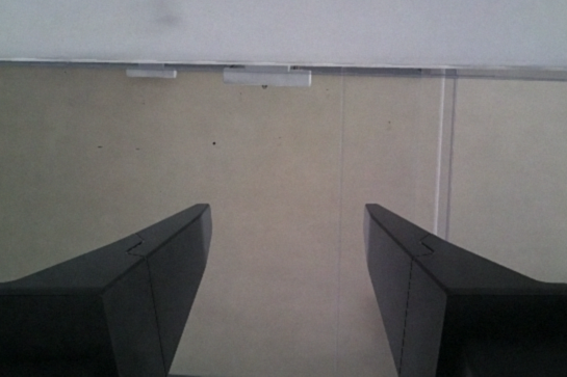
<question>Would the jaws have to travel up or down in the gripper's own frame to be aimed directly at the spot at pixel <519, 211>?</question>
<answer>Down</answer>
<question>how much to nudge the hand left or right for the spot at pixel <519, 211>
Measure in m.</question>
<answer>Right: 0.143 m</answer>
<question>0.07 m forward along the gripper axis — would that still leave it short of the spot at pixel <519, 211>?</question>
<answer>Yes</answer>
